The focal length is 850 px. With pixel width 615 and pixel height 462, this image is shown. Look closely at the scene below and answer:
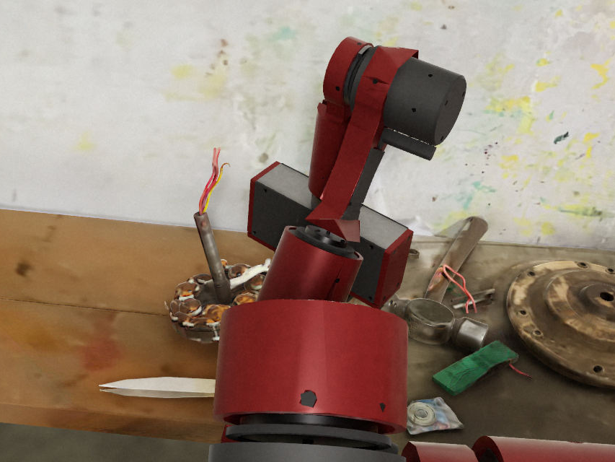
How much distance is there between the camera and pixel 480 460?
0.385 metres

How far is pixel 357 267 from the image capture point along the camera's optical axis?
71.2cm

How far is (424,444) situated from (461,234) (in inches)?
33.20

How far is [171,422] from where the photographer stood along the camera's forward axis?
90.0 cm

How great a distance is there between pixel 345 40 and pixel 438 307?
44.0 cm

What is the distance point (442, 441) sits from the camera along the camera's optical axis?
2.974 ft

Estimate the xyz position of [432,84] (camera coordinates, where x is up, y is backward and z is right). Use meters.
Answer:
(0.113, -0.658, 0.096)

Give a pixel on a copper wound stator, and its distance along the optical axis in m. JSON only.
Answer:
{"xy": [194, 302], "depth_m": 0.982}

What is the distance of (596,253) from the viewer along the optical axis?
121.5 centimetres

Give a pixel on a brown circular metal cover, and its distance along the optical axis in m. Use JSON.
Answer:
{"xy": [613, 323], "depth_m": 1.017}

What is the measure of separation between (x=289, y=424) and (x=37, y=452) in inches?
49.71

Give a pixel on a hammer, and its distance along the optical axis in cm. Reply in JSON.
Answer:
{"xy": [431, 328], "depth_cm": 101.1}

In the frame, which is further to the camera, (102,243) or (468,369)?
(102,243)

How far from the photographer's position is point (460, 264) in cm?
113.7

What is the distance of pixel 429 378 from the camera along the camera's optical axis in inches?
38.63

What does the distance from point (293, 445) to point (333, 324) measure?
5.0 centimetres

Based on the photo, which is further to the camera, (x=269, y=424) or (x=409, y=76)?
(x=409, y=76)

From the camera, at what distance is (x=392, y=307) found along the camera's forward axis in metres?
1.039

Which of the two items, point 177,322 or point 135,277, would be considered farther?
point 135,277

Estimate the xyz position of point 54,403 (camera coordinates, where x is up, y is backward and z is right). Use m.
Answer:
(-0.184, -0.901, -0.271)
